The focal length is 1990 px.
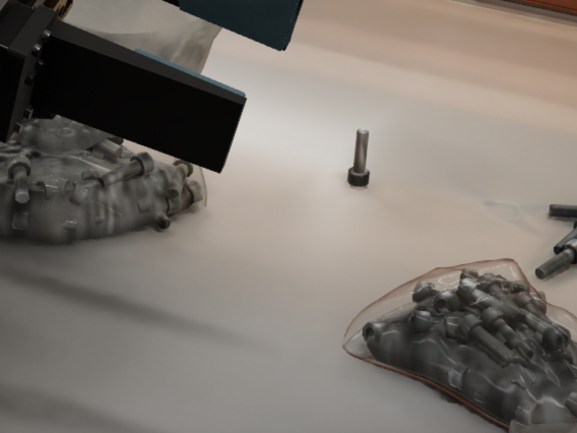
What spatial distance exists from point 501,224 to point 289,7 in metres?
0.22

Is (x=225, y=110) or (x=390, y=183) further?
(x=390, y=183)

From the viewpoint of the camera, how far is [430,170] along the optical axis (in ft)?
2.99

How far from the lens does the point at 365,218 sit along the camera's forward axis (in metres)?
0.87

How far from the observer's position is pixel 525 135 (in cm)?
95.1

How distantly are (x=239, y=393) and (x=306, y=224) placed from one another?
13.7 centimetres

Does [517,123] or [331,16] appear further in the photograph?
[331,16]

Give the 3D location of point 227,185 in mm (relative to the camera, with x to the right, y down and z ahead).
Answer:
(-27, -14, 885)

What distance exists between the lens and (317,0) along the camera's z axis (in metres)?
1.08

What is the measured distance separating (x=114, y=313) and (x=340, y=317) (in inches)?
3.53

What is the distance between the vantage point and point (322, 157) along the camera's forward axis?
0.92 metres

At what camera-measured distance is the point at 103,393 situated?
73.2 cm

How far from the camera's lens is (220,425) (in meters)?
0.72

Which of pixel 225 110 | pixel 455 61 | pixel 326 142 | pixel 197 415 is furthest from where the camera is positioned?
pixel 455 61

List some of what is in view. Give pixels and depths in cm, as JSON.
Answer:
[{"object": "screw", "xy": [572, 249], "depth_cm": 83.8}]

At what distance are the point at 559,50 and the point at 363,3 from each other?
11.2cm

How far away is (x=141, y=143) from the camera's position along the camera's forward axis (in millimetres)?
641

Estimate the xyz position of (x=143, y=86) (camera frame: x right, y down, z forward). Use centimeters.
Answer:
(-4.5, -4.1, 62.6)
